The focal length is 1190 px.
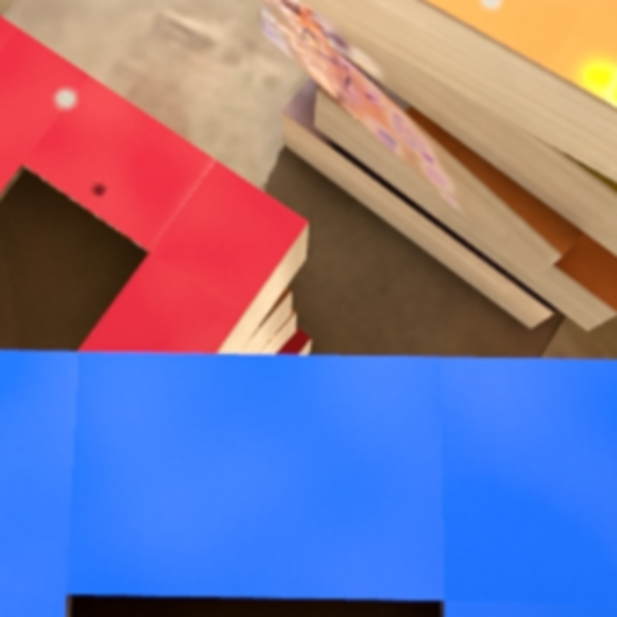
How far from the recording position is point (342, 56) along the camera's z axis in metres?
0.321

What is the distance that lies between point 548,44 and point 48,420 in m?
0.162

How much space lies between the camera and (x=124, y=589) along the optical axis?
0.112 meters

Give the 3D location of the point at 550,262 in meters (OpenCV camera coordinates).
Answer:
(0.066, -0.013, 0.326)

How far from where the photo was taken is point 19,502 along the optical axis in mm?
113

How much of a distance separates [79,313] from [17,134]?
0.155 ft

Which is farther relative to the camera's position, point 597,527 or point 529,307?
point 529,307

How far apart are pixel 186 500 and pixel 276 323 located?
0.182 meters

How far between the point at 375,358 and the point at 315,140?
29.0 cm

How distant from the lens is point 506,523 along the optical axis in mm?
114

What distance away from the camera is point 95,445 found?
114mm

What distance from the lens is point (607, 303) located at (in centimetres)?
34.9

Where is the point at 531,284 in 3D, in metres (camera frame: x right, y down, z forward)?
(0.071, -0.008, 0.383)

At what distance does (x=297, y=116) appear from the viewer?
0.396m

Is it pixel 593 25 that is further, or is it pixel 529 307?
pixel 529 307

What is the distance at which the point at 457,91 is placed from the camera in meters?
0.280
